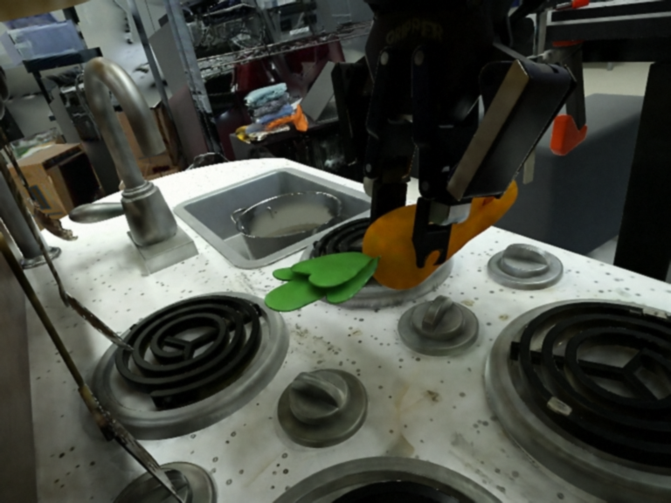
Prompt: Is it the hob knob at column 439, row 315 or the tap lever at column 89, row 212 that's closer to the camera?
Response: the hob knob

Prompt: Between the hob knob at column 439, row 315 and the tap lever at column 89, row 212, how far is it?
Response: approximately 14.7 inches

Prompt: How far back from the lens is the orange carrot at column 396, row 270?
Response: approximately 8.8 inches

